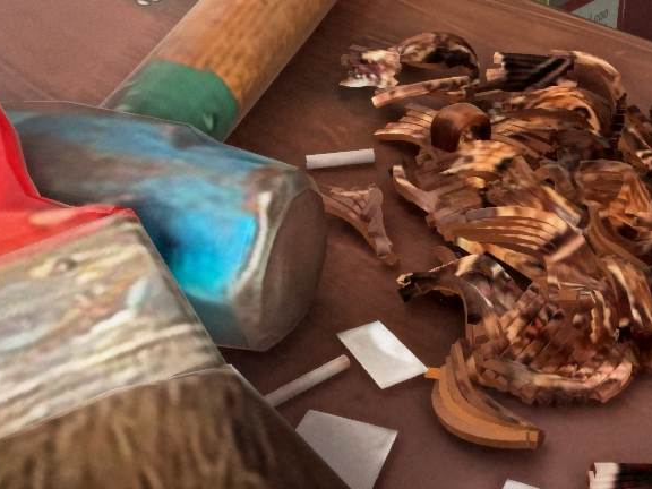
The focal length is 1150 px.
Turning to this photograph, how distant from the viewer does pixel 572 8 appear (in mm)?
1557

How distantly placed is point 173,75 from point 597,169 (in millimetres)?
104

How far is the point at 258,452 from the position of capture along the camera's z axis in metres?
0.18

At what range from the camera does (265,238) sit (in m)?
0.22

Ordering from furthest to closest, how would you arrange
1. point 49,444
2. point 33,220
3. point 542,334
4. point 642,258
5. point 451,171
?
point 451,171 > point 642,258 > point 542,334 > point 33,220 > point 49,444

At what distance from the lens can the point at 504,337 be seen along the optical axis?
0.24 metres

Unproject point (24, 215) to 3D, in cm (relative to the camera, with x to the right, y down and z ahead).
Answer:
(-5.5, -0.5, 21.3)

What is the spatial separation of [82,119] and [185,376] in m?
0.09

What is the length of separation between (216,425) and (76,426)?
2.2 cm

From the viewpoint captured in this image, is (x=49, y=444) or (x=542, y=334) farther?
(x=542, y=334)

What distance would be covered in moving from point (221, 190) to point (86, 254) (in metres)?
0.03

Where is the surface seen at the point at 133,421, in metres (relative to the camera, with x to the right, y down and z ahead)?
(-0.030, 0.027, 0.178)

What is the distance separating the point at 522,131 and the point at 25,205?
0.14 m

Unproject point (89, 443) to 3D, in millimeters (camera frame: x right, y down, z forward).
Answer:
(-35, 30, 174)

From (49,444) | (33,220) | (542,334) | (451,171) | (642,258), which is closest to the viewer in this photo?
(49,444)

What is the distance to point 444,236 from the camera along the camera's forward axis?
0.883 ft

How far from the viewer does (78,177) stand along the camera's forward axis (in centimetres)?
23.5

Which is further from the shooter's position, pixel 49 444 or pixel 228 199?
pixel 228 199

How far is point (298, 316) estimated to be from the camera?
9.61 inches

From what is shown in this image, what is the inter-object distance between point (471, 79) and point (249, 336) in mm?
132

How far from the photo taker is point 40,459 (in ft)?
0.56

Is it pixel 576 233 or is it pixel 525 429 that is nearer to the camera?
pixel 525 429

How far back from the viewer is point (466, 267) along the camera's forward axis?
0.815ft
